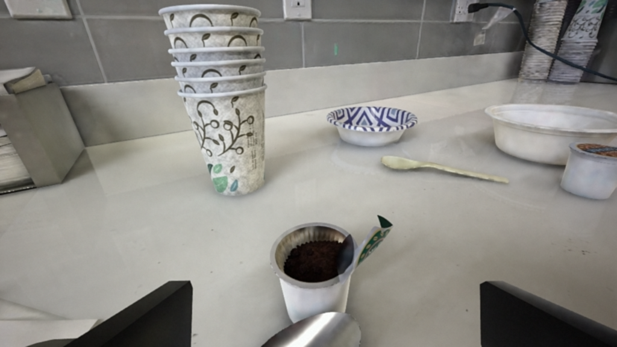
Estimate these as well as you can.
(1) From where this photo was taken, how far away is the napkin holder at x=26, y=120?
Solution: 0.298 m.
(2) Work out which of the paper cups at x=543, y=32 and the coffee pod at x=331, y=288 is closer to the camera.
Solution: The coffee pod.
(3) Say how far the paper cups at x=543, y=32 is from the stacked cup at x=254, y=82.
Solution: 1.157 m.
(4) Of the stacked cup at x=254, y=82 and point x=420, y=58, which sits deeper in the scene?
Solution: Point x=420, y=58.
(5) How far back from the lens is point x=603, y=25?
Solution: 0.862 m.
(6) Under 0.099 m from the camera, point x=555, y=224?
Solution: Nope.
